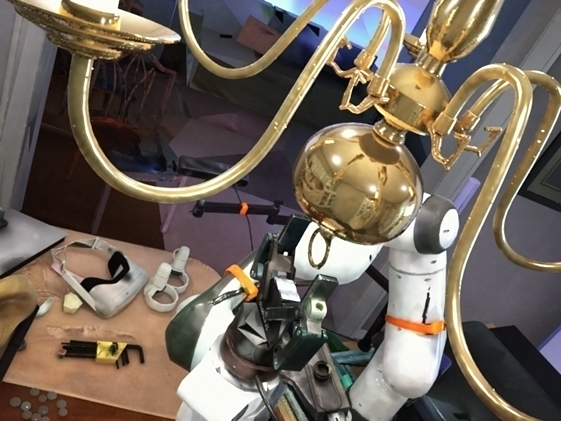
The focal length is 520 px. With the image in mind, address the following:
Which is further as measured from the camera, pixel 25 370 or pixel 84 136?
pixel 25 370

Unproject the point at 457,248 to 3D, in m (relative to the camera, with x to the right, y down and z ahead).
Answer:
(0.118, 0.025, 0.345)

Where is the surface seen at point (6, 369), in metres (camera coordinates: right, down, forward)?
(-0.584, 0.339, 1.102)

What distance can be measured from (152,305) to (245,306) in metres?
0.968

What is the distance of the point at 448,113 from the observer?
1.223 feet

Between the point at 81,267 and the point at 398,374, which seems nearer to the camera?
the point at 398,374

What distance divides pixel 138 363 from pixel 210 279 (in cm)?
43.0

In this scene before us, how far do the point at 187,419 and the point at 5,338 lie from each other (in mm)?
728

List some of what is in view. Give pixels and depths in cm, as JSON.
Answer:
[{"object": "white vr headset", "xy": [125, 288], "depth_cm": 136.3}, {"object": "white vr controller", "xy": [156, 284], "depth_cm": 146.4}]

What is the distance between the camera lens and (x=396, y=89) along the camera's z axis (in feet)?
1.285

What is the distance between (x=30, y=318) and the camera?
1215 mm

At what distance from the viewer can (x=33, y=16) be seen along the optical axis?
0.710 feet

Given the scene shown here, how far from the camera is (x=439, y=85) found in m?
0.401

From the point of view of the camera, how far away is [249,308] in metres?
0.565

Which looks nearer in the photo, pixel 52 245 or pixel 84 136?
pixel 84 136

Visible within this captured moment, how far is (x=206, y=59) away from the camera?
0.523 m

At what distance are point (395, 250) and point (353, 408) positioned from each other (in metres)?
0.398

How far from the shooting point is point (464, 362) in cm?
32.7
